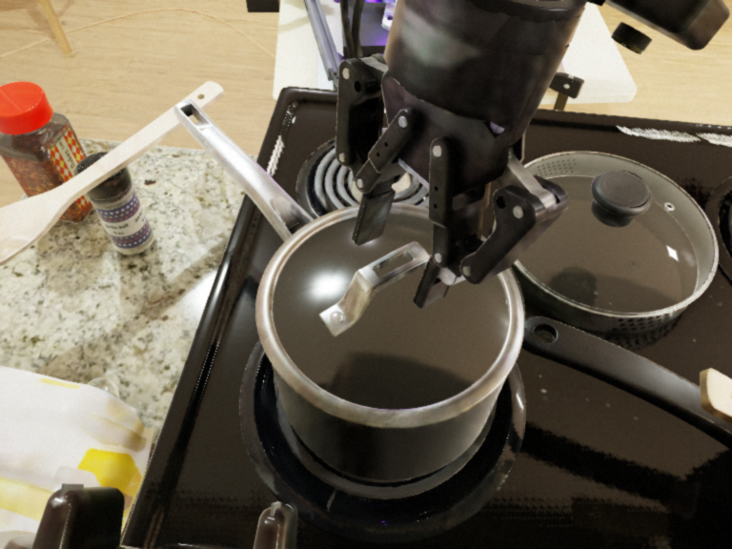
Okay, how far behind the black cookware at (596, 362) does the small spice jar at (129, 237) sit? Measure in mm. Number only.
Answer: 209
What's the spatial distance between the small spice jar at (129, 237) and the black cookware at (596, 362)? Measure in mm. Number only.
Answer: 469
how far away is the wooden spoon at (27, 215) from the camera in this shot
Measure in mm. Number only.
Answer: 523
What's the camera's distance to the spot at (165, 477)? Measure in mm. Number only.
Answer: 447
What's the distance from my viewpoint to the spot at (165, 526)? Measure in mm. Number only.
Answer: 433
Between the wooden spoon at (27, 215) and the spot at (165, 477), how far is it? Measure in mm. Number only.
Answer: 262
